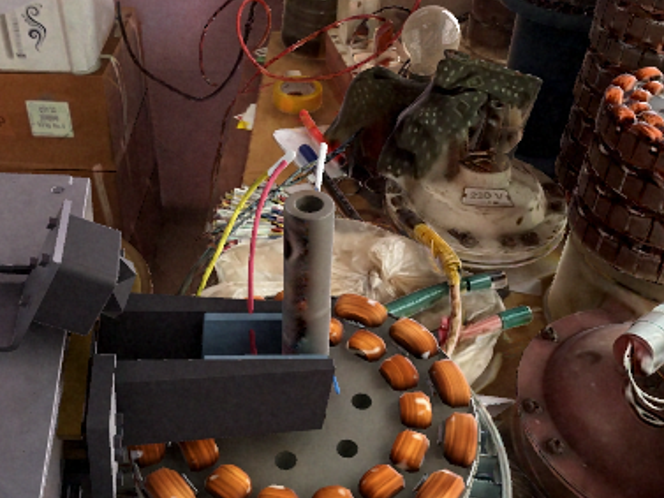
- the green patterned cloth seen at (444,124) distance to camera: 59.1 cm.
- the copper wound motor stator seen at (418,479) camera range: 24.3 cm.
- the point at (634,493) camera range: 42.2 cm.
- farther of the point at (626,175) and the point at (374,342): The point at (626,175).
